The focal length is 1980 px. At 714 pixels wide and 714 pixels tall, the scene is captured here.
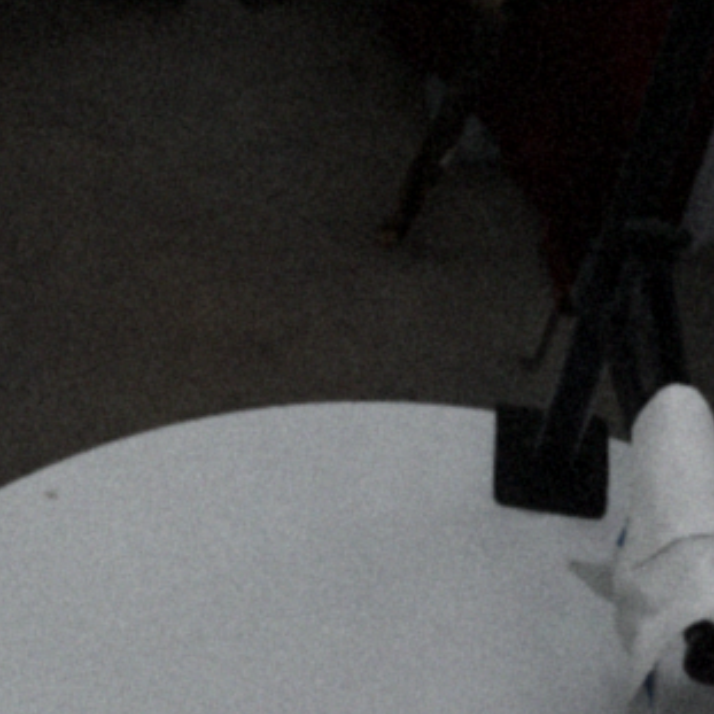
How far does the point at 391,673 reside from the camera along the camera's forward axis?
1204mm

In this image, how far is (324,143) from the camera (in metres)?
2.535

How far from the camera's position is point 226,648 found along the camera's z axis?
3.941ft

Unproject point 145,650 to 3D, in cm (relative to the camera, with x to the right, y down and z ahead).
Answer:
(-12.4, 17.2, 119.3)

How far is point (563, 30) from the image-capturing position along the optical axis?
7.591ft

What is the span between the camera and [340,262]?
7.876 ft

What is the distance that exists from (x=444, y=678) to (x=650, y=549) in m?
0.251

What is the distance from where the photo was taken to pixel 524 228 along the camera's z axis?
2.479 metres

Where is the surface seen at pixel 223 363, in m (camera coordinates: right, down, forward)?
(-0.151, 0.007, 2.274)

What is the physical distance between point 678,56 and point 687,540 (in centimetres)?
25.6

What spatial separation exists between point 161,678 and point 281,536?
0.126m

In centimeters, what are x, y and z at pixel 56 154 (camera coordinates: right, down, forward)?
(-37.1, -25.0, 246.0)

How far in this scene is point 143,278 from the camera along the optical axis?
7.690ft

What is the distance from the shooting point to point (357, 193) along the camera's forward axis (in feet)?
8.142

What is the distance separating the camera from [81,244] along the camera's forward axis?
7.768 feet

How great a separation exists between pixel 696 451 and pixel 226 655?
335 mm
